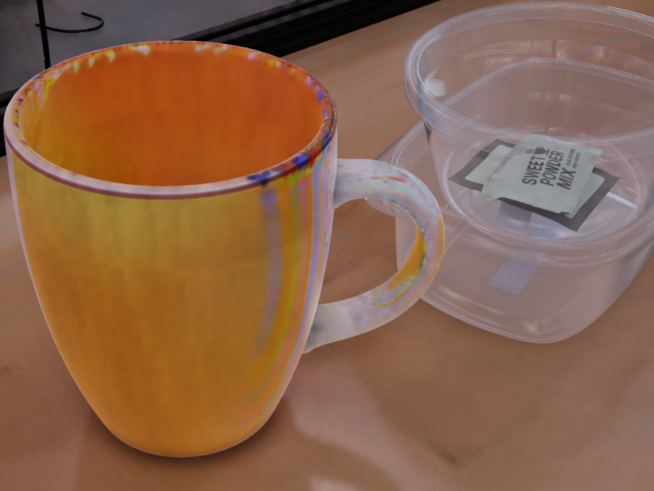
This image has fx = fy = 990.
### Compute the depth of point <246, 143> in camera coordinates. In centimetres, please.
31.0 cm.

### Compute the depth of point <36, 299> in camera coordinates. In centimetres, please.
35.8 cm.

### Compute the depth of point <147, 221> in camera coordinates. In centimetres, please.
23.1 cm.

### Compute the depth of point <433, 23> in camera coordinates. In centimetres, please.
58.6 cm.

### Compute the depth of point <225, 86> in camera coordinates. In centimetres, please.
30.2 cm.

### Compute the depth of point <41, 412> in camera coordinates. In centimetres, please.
31.2 cm.

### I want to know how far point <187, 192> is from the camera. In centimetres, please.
22.8 cm.

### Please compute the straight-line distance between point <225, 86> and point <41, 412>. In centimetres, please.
11.7 cm.

